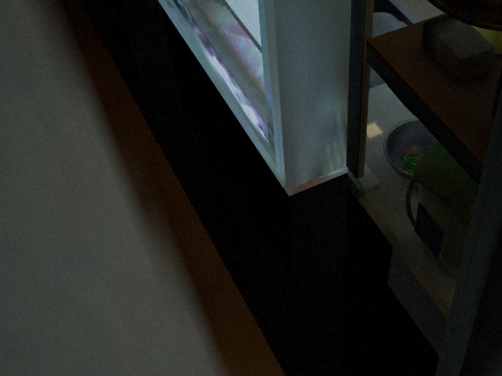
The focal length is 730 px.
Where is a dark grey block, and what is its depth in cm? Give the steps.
Location: (450, 40)
Edges: (431, 20), (484, 73)
Size in pixels = √((484 − 431)² + (73 − 20)²) = 75 px
Physical size ≈ 12.2 cm
Distance from the camera = focal length × physical size / size in pixels = 730 × 12.2 / 75 = 118.7 cm
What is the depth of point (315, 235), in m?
1.667
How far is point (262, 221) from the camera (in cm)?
260.8
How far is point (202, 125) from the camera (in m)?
2.931
